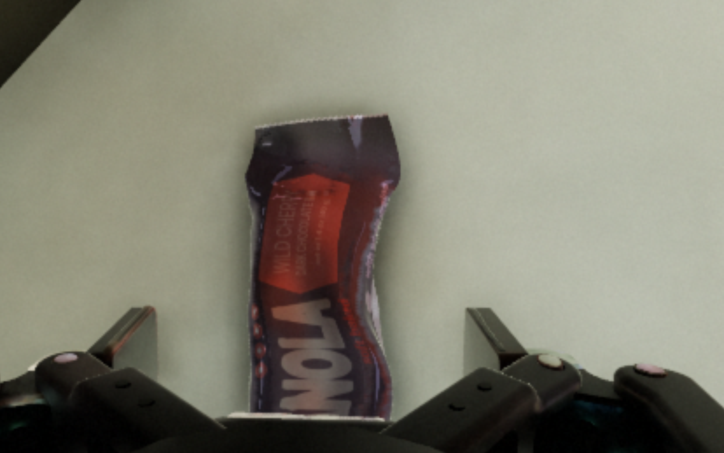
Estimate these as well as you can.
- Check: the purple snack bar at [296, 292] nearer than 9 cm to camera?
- Nope.
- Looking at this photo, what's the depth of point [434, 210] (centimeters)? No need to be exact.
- 23 cm.
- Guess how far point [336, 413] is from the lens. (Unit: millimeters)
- 187 mm.
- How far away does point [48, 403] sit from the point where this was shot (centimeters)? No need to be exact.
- 12 cm.
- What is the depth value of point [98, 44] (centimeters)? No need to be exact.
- 25 cm.
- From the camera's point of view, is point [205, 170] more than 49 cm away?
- Nope.
